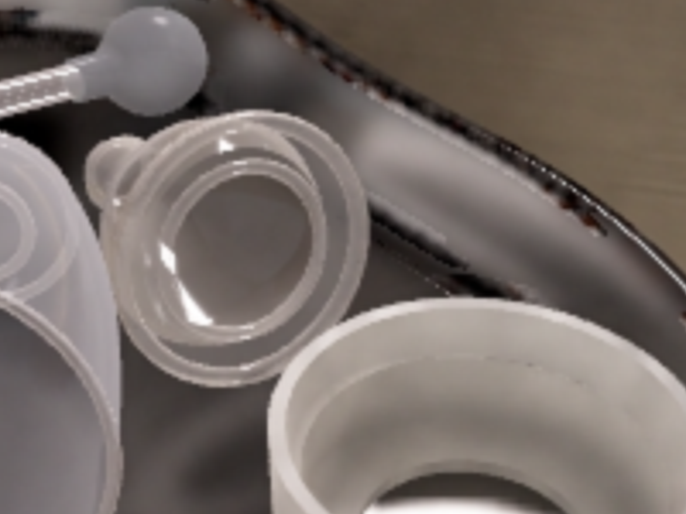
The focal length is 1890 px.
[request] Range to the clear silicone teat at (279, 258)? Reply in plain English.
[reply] 26.7 cm from the camera.
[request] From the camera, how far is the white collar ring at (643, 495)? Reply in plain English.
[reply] Close to 23.3 cm.
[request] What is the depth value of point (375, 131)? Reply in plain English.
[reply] The depth is 28.6 cm.
